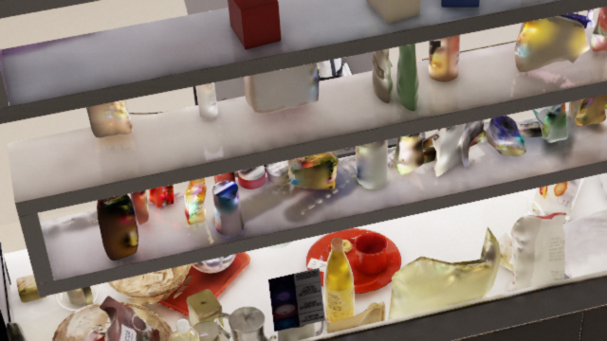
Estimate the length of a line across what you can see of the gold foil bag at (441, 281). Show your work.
Actual size ≈ 30.6 cm
Endpoints: (389, 305), (500, 256)
Apparent size = √((500 - 389)² + (305 - 256)²) = 121 px
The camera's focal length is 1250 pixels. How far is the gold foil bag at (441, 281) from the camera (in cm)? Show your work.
Distance = focal length × actual size / apparent size = 1250 × 30.6 / 121 = 316.1 cm
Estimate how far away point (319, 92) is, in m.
2.843
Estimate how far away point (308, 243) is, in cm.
352.3
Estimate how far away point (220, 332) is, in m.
3.271
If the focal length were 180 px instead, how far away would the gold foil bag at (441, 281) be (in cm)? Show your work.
Distance = focal length × actual size / apparent size = 180 × 30.6 / 121 = 45.5 cm
